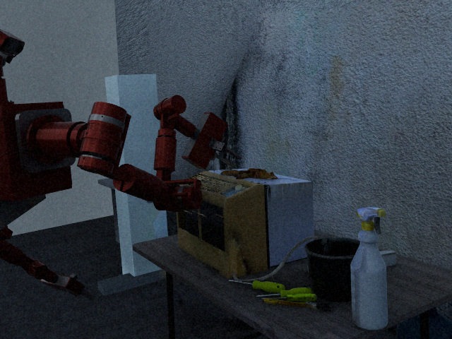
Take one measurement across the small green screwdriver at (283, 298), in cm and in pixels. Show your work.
Real size ≈ 14.0 cm
Endpoints: (262, 298), (316, 298)
Size in pixels = 316 − 262 = 54 px
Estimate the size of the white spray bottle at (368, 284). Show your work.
Real size ≈ 22.1 cm
Endpoints: (367, 230), (370, 329)
Size in pixels = √((370 − 367)² + (329 − 230)²) = 99 px
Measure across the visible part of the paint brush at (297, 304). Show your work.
Real size ≈ 17.0 cm
Endpoints: (264, 302), (330, 307)
Size in pixels = √((330 − 264)² + (307 − 302)²) = 66 px
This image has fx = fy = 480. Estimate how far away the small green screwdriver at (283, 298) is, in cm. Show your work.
Depth = focal length × real size ÷ size in pixels = 480 × 14.0 ÷ 54 = 124.4 cm
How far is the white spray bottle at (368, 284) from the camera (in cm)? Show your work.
Depth = focal length × real size ÷ size in pixels = 480 × 22.1 ÷ 99 = 107.2 cm
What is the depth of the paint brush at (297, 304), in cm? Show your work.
Depth = focal length × real size ÷ size in pixels = 480 × 17.0 ÷ 66 = 123.6 cm
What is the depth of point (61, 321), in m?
2.73
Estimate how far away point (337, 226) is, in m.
2.52
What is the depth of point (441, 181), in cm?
197.9
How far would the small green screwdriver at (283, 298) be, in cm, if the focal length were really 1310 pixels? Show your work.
Depth = focal length × real size ÷ size in pixels = 1310 × 14.0 ÷ 54 = 339.6 cm
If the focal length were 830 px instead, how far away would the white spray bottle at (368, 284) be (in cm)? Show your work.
Depth = focal length × real size ÷ size in pixels = 830 × 22.1 ÷ 99 = 185.3 cm
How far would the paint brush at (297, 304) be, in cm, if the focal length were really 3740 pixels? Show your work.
Depth = focal length × real size ÷ size in pixels = 3740 × 17.0 ÷ 66 = 963.3 cm
